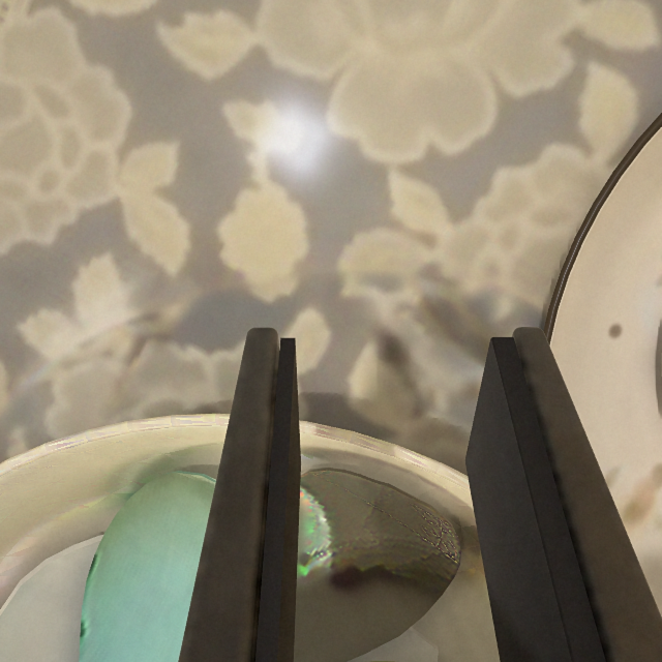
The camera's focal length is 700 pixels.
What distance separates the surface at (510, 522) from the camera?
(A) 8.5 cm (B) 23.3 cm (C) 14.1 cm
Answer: A
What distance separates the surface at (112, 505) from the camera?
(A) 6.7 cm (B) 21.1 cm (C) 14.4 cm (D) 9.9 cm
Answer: B
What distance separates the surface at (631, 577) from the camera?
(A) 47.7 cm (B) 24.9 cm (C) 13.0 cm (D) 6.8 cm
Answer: D
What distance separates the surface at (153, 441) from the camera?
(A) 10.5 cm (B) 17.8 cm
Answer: B
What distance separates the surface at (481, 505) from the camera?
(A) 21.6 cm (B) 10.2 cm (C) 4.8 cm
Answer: B
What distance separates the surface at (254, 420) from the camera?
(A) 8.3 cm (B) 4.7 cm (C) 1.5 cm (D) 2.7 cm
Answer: A
